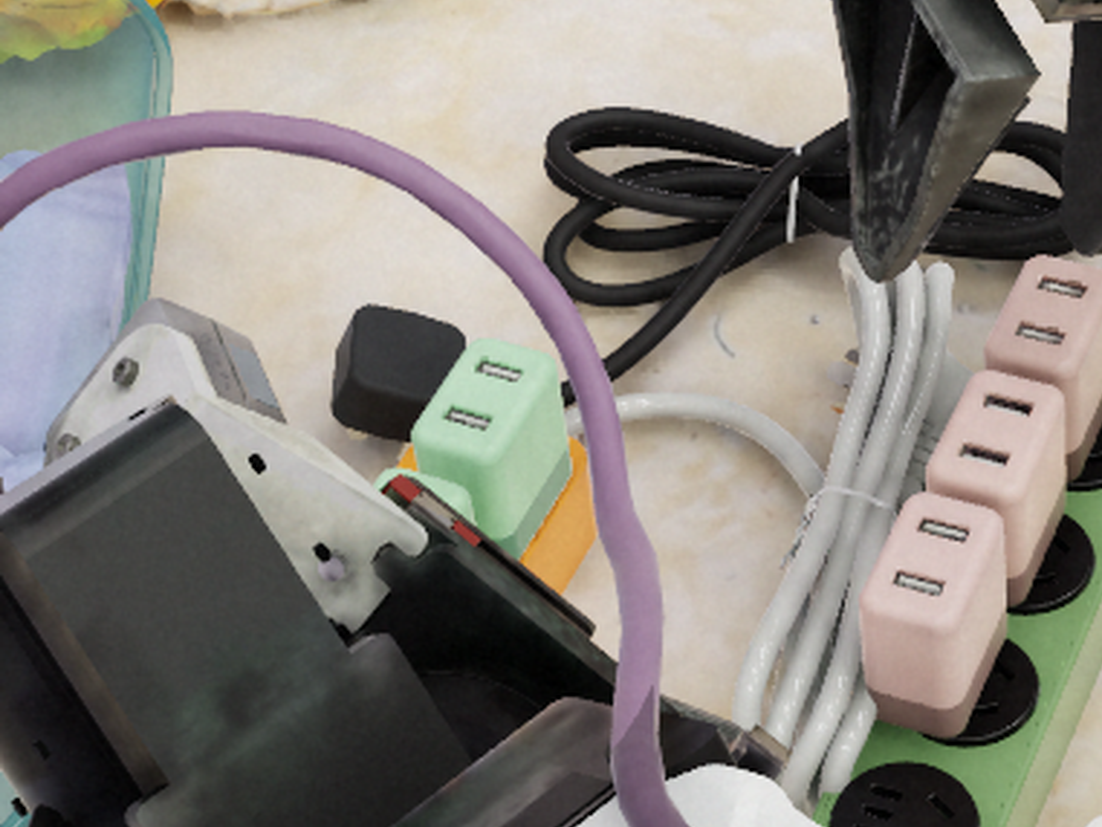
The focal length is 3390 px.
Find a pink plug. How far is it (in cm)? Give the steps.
Pixel: (953, 617)
Edge pixels: (932, 495), (932, 737)
Size in the image = 737 − 495 = 242 px
Real size ≈ 6.0 cm
Distance = focal length × real size / size in the image = 3390 × 6.0 / 242 = 84.0 cm
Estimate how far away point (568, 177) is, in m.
1.019
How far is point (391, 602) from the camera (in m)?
0.645
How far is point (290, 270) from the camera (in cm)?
103.8
